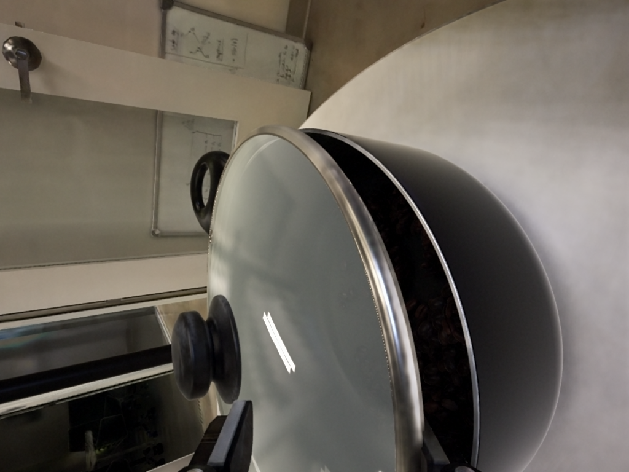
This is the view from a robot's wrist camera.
how much farther is the spot at pixel (455,440) compared to the spot at pixel (607,288)
Answer in meters. Reply in plain English.
That's about 0.049 metres.
Is distance camera to the spot at pixel (168,66) smaller than 2 metres? Return a boolean.
True
How far off is the spot at pixel (465,26) from whoever took this picture, in meters? Reply in plain English.
Depth: 0.232 metres.
